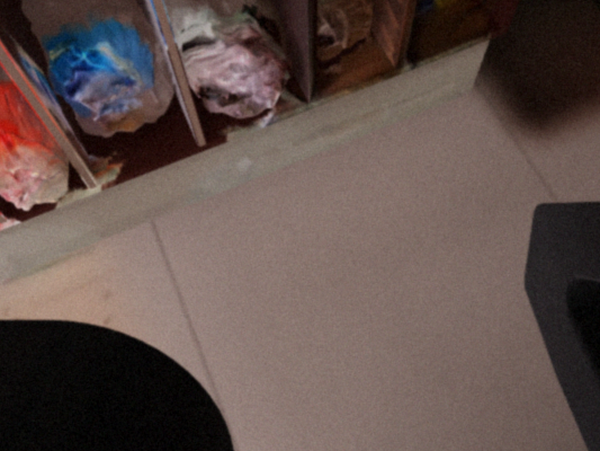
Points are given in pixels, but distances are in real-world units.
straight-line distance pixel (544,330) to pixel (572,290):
1 cm
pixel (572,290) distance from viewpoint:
9 cm
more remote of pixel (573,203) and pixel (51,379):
pixel (573,203)
